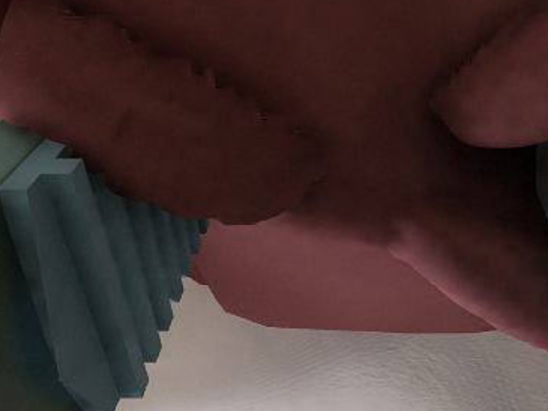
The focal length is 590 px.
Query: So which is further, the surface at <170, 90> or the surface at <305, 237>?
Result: The surface at <305, 237>
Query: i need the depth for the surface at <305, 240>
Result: About 7.5cm
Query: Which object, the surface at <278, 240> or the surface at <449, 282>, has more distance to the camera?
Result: The surface at <278, 240>
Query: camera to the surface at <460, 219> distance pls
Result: About 6.4cm
